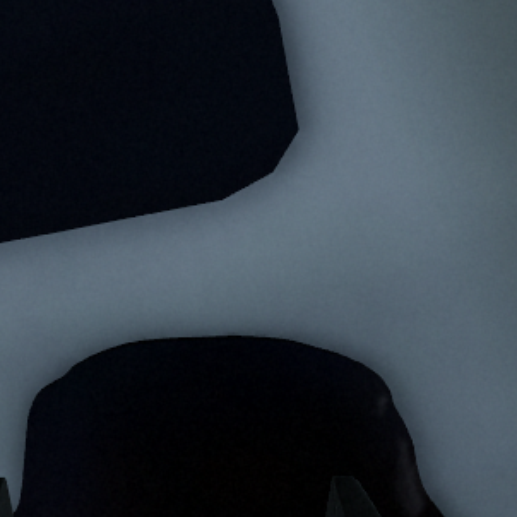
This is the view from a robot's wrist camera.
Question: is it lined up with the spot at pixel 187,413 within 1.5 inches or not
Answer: no

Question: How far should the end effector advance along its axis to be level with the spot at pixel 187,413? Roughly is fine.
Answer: The forward offset of the spot at pixel 187,413 from the gripper's fingertips along the gripper's pointing direction is 9 centimeters.

